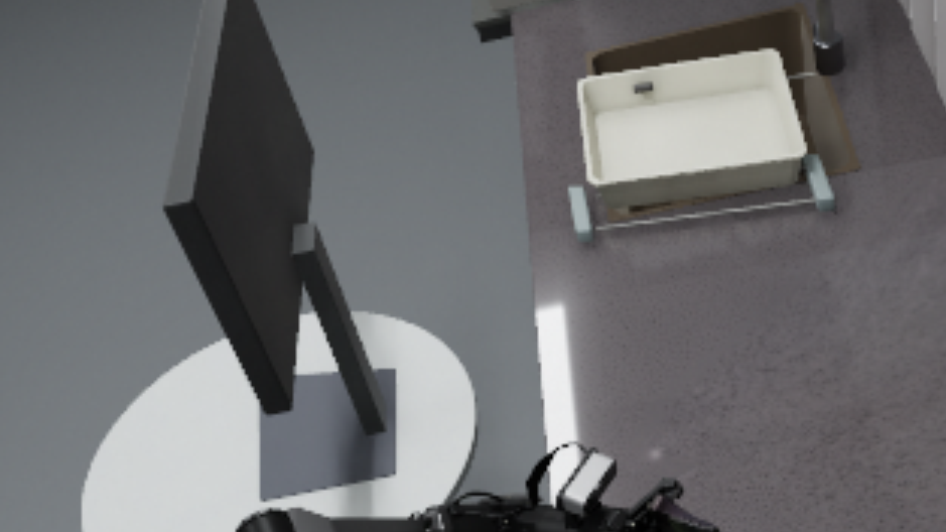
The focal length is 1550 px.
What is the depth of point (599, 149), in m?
2.322
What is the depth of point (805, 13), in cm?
245.8
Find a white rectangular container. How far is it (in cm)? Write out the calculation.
Pixel: (651, 143)
Endpoints: (586, 154), (800, 129)
Span in the image = √((800 - 586)² + (154 - 129)²) = 215 px
True span ≈ 30.9 cm
Depth = focal length · true span / span in the image = 1550 · 30.9 / 215 = 222.8 cm
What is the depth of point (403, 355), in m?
2.320
